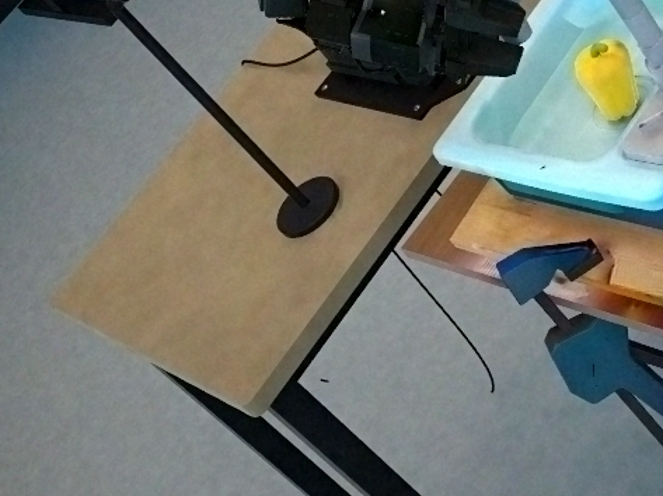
Question: Would you mind estimating how wide the yellow bell pepper seen at column 606, row 67 is?
Answer: 43 mm.

Question: Tell me how far into the scene the yellow bell pepper seen at column 606, row 67 sits, measured from the camera.
Answer: 1135 mm.

